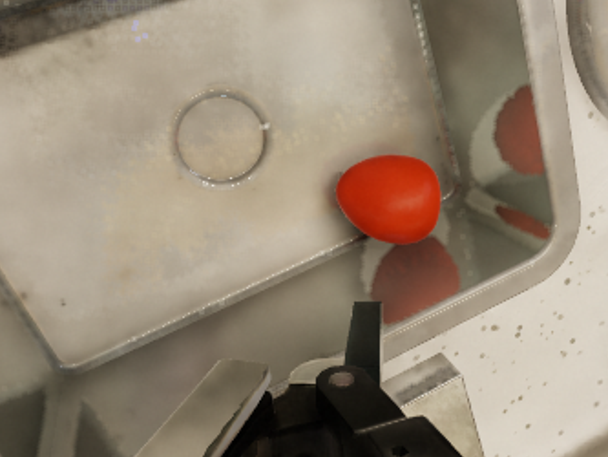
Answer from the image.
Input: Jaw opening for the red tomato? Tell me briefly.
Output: I'd estimate 4.6 cm.
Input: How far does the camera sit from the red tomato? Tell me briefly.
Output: Looks like 27.5 cm.
